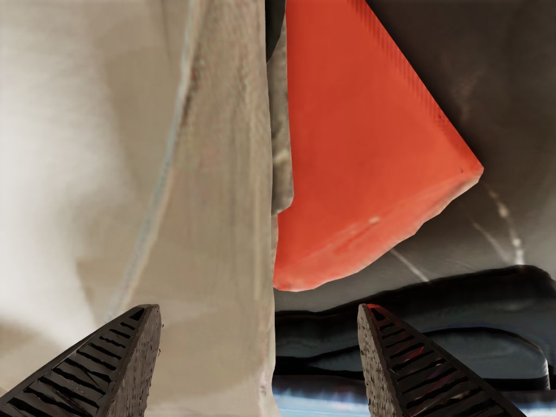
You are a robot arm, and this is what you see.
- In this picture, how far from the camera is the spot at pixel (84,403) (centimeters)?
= 10.3
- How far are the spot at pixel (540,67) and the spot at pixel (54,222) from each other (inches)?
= 6.9
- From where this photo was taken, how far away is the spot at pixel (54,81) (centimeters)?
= 12.7
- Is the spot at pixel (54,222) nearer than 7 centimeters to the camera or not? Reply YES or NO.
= NO
